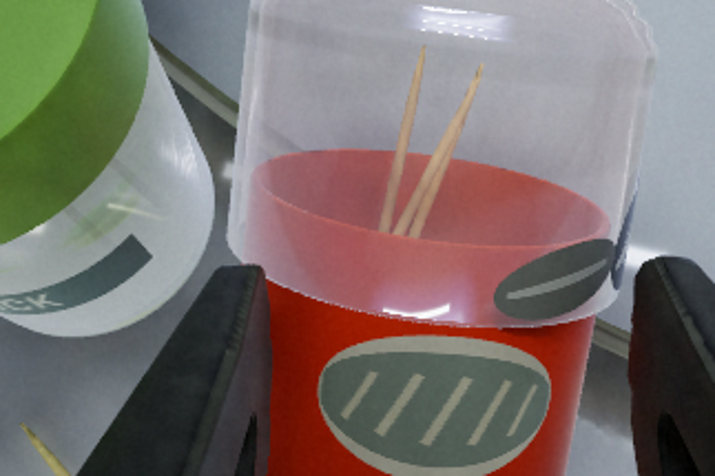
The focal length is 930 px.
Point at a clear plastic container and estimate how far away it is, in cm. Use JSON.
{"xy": [430, 74], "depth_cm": 9.0}
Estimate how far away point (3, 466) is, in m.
0.15
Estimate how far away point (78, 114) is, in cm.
9.8
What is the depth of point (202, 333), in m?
0.08
